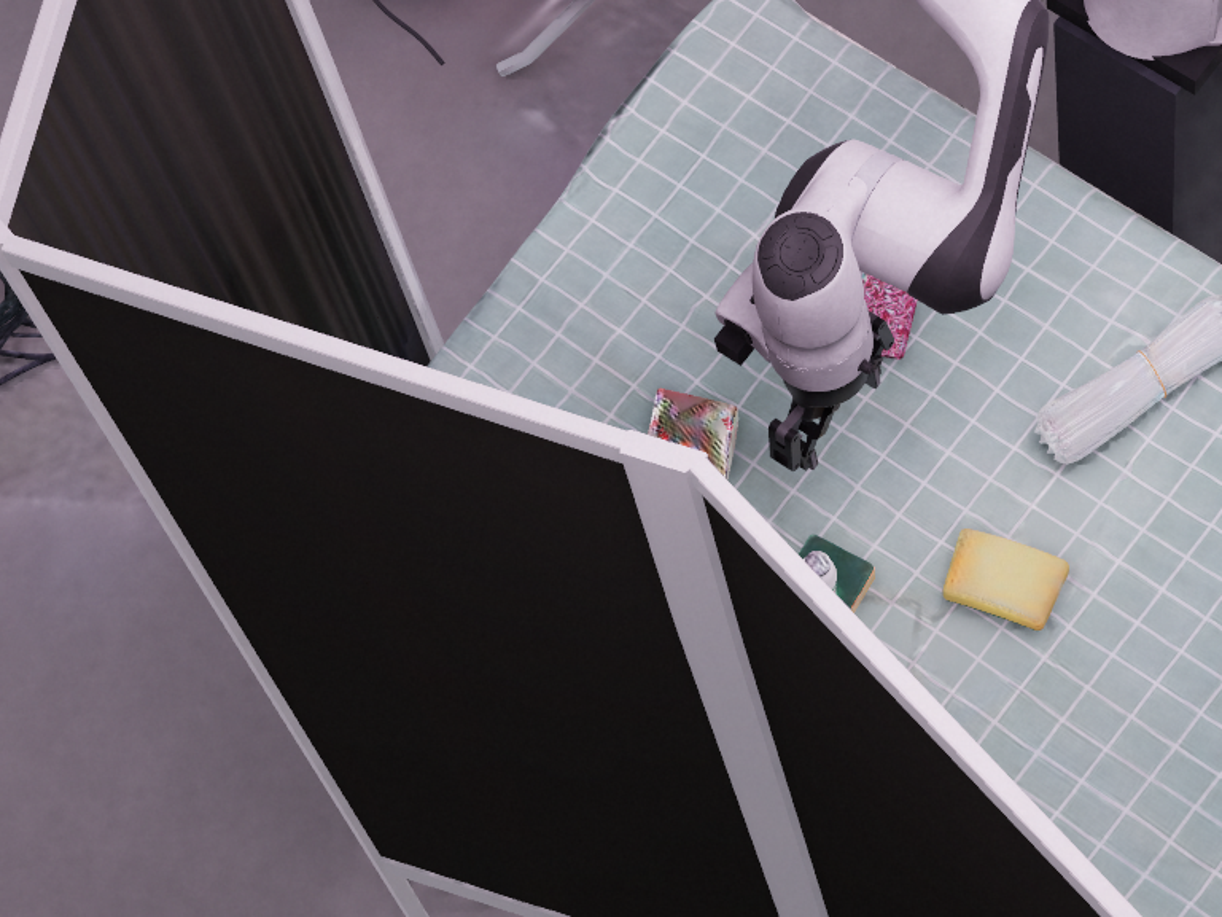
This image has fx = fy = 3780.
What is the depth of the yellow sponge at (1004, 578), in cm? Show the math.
Real span ≈ 10.0 cm
Edges: (951, 561), (1058, 597)
Span in the image = √((1058 - 951)² + (597 - 561)²) = 113 px
Depth = focal length · real span / span in the image = 3780 · 10.0 / 113 = 334.5 cm
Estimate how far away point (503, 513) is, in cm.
271.1
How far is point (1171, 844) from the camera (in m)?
3.312
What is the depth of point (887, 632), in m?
3.430
